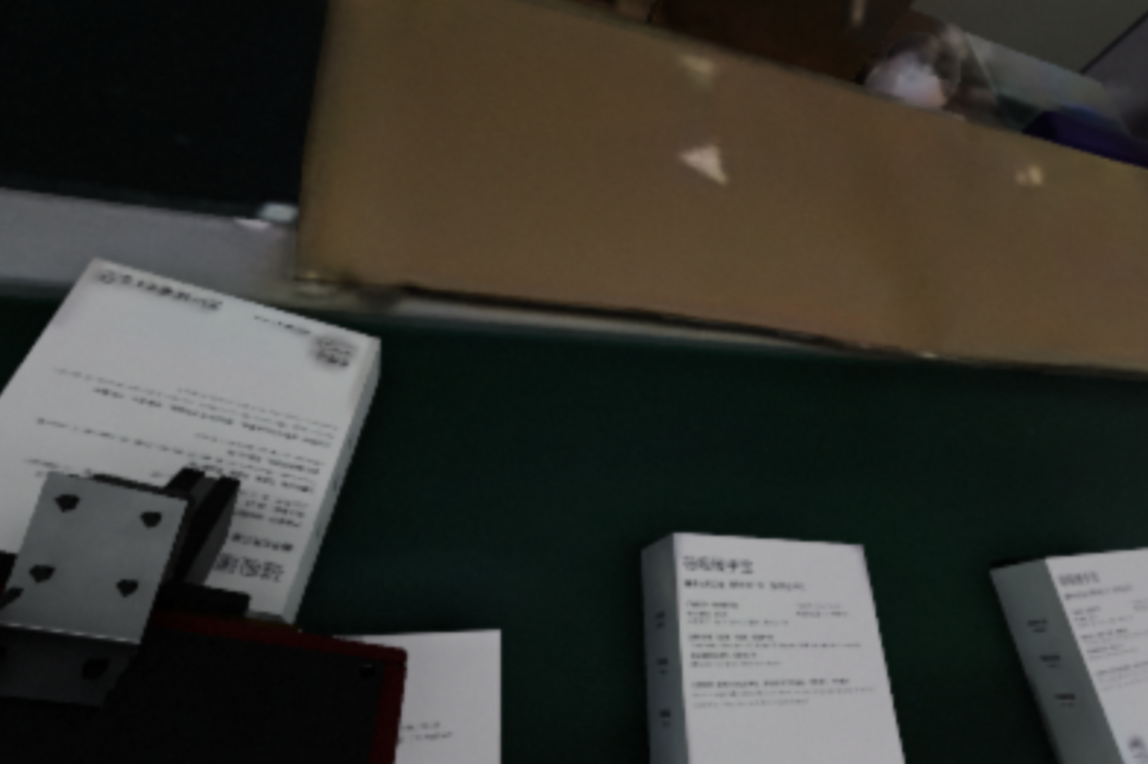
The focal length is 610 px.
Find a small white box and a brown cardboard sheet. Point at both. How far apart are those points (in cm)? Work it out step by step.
Small white box: at (724, 703), depth ≈ 28.6 cm
Brown cardboard sheet: at (666, 159), depth ≈ 47.7 cm
Gap in the image plane ≈ 33.5 cm
Depth gap = 47.7 − 28.6 = 19.1 cm
Total distance = √(gap in the image plane² + depth gap²) = √(33.5² + 19.1²) = 38.6 cm
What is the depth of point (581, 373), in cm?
38.2
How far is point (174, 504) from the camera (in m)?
0.14
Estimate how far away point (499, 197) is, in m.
0.40
